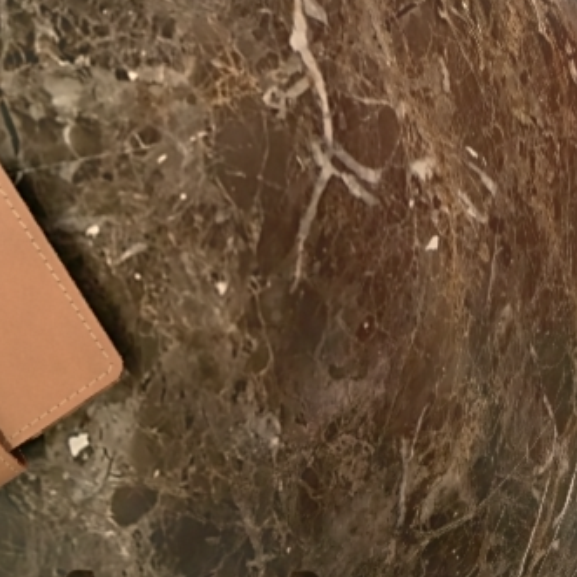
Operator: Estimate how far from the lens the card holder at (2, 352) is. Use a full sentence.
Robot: From the viewpoint of this photo, the card holder at (2, 352) is 114 mm away.
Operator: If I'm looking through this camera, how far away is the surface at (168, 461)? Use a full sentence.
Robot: The surface at (168, 461) lies at roughly 159 mm from the camera.
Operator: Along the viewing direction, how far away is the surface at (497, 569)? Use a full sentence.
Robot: The surface at (497, 569) lies at roughly 285 mm from the camera.
